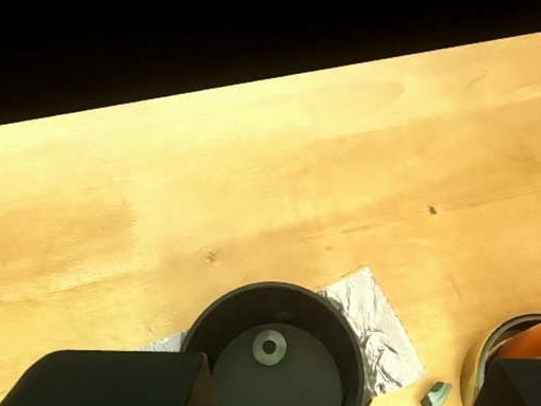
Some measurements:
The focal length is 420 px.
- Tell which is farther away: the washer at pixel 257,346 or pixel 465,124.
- pixel 465,124
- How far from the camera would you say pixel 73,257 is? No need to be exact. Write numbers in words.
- twenty-eight centimetres
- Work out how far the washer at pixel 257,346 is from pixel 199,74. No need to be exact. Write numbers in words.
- forty-seven centimetres
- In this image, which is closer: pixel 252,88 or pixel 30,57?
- pixel 252,88
